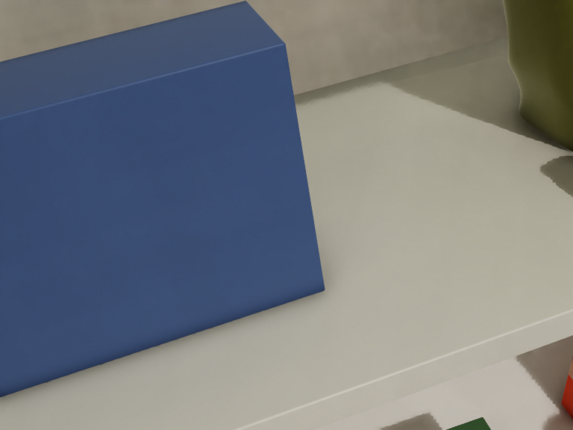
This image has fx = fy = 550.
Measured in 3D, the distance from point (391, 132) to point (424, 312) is 0.157 m.
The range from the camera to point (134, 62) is 0.195 m.
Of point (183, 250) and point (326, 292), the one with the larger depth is point (326, 292).
